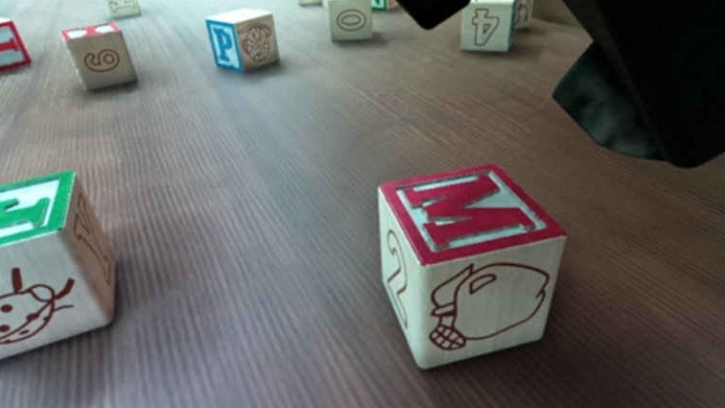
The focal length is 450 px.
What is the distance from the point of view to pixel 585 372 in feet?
0.308

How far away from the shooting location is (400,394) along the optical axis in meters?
0.092

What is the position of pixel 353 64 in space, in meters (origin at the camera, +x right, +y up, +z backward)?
(-0.006, 0.086, -0.280)

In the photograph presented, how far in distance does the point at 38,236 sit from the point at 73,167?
107 millimetres

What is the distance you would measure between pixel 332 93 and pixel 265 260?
13.4 centimetres

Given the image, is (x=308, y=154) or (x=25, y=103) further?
(x=25, y=103)

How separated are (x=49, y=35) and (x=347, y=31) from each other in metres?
0.287

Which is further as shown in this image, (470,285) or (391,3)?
(391,3)

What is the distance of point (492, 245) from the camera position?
0.272 ft

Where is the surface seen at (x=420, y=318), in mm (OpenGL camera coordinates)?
(11, -22, -88)

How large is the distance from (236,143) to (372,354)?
0.126 metres

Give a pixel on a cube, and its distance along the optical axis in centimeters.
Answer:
(459, 241), 8.6 centimeters

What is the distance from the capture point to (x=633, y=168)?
15.9cm

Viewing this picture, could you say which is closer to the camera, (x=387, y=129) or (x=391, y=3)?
(x=387, y=129)

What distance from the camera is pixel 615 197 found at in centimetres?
14.5

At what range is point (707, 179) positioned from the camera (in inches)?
5.94

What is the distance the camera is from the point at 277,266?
128 millimetres

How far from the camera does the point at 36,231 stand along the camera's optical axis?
9.6cm
